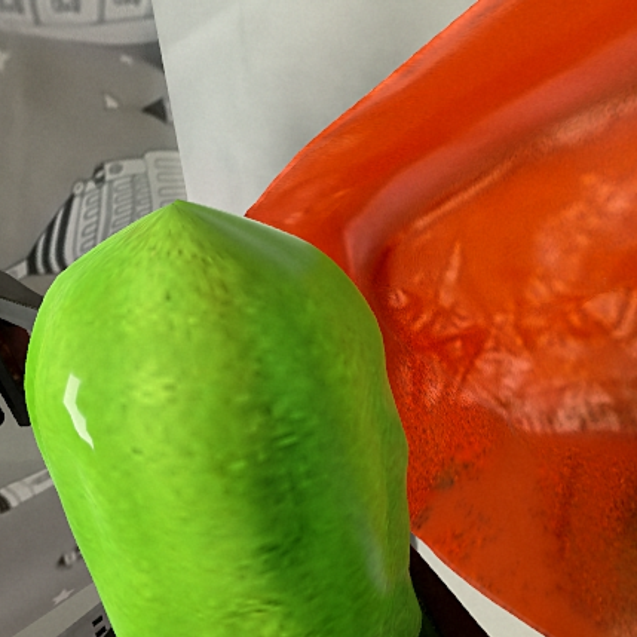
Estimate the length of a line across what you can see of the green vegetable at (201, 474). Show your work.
Real size ≈ 4.0 cm
Opposite edges: (63, 508), (402, 427)
Size in the image = √((402 - 63)² + (508 - 427)²) = 349 px
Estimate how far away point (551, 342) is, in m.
0.188
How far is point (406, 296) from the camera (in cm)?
24.7
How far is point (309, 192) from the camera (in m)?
0.190
